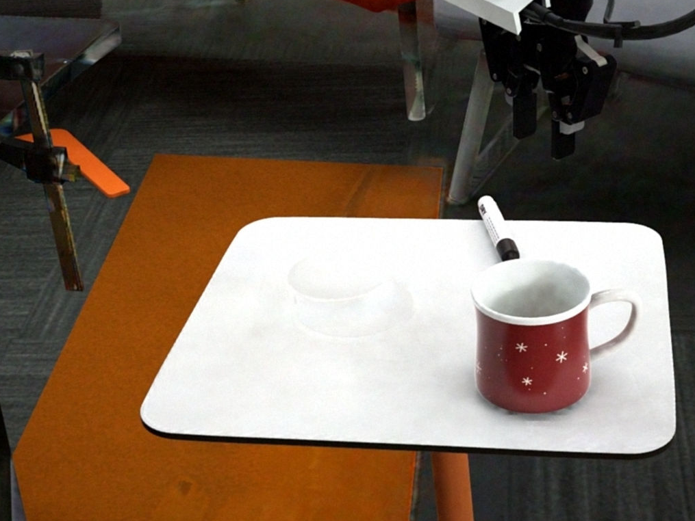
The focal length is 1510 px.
camera to the spot at pixel [255, 448] distance pls Estimated at 2.22 m.
Less than 4 m from the camera: is that where the spot at pixel [357, 119] is? yes
Determine whether the spot at pixel [285, 502] or the spot at pixel [657, 217] is closer to the camera. The spot at pixel [285, 502], it seems.
Can you measure the spot at pixel [556, 225] to the spot at pixel [357, 119]? Estimated: 1.83 m.
I need to know which is nearer the camera, the spot at pixel [556, 225] or the spot at pixel [75, 464]. The nearer one is the spot at pixel [556, 225].
Using depth, how far is the spot at pixel [657, 217] from the spot at pixel [272, 414]? 1.69 m
How far is it from the spot at pixel [255, 448] over to the spot at pixel [285, 502]? Just about 0.14 m.
